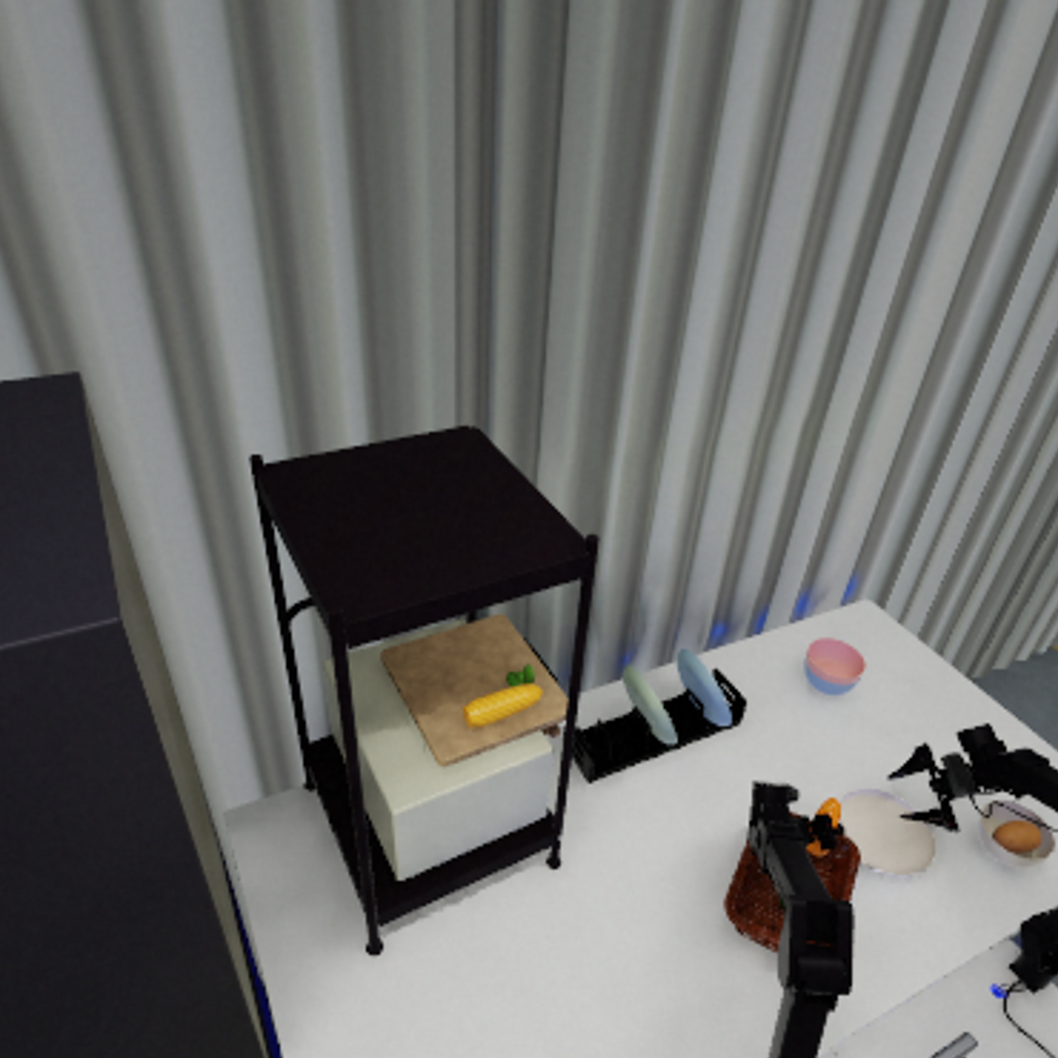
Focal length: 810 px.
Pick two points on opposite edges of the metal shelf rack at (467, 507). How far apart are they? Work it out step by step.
Physical size: about 78.2 cm
Opposite edges: (413, 435), (487, 877)
Size in the image = sqrt((487 - 413)^2 + (877 - 435)^2) = 448 px
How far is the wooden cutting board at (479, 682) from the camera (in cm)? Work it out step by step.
Physical size: about 26.7 cm
Opposite edges: (408, 711), (542, 658)
Size in the image = sqrt((542 - 408)^2 + (711 - 658)^2) = 144 px
Distance from the camera = focal length * physical size / size in the image = 810 * 26.7 / 144 = 150.2 cm
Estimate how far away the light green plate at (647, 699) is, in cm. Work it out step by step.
Physical size: about 18.6 cm
Opposite edges: (624, 669), (673, 743)
Size in the image = sqrt((673 - 624)^2 + (743 - 669)^2) = 89 px
Distance from the camera = focal length * physical size / size in the image = 810 * 18.6 / 89 = 169.3 cm
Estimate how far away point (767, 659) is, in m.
2.094
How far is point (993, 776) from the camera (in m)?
1.464
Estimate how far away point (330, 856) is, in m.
1.552
